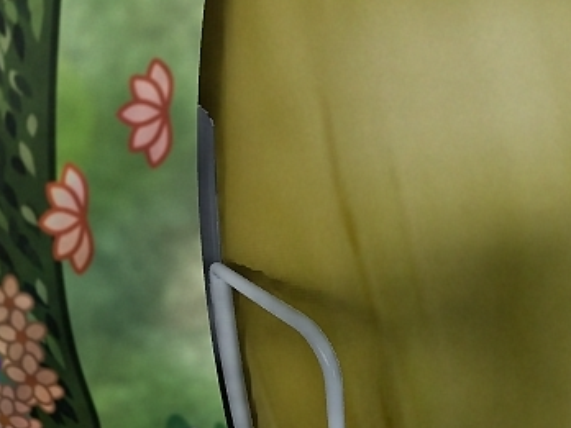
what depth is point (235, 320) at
approximately 104 mm
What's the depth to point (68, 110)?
approximately 79 mm
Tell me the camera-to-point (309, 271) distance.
approximately 92 mm
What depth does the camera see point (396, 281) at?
approximately 81 mm
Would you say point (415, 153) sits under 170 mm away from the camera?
yes
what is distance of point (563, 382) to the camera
approximately 63 mm
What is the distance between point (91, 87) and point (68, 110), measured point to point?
approximately 7 mm
